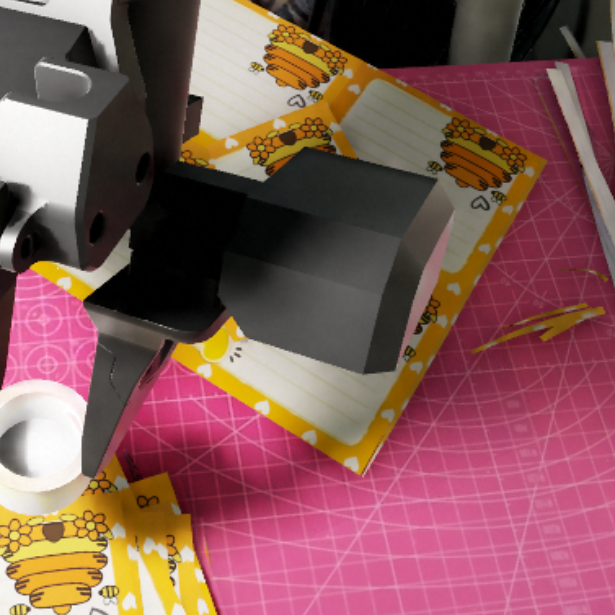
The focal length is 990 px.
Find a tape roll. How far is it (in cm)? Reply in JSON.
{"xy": [38, 483], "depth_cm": 27.3}
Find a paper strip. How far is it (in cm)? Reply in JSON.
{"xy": [575, 123], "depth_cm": 46.6}
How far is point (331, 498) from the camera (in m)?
0.378
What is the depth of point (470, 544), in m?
0.373
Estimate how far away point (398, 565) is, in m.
0.368
